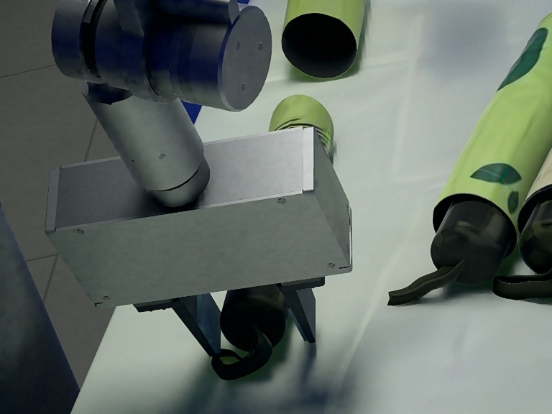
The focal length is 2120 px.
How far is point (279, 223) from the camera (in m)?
1.139
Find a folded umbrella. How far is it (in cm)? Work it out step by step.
Position in the image: (479, 249)
Edge pixels: (430, 247), (483, 283)
Size in the image = √((483 - 430)² + (283 - 247)²) = 64 px
True size ≈ 3.8 cm
Depth = focal length × true size / size in the image = 2120 × 3.8 / 64 = 125.9 cm
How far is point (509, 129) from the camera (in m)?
1.307
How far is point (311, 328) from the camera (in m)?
1.245
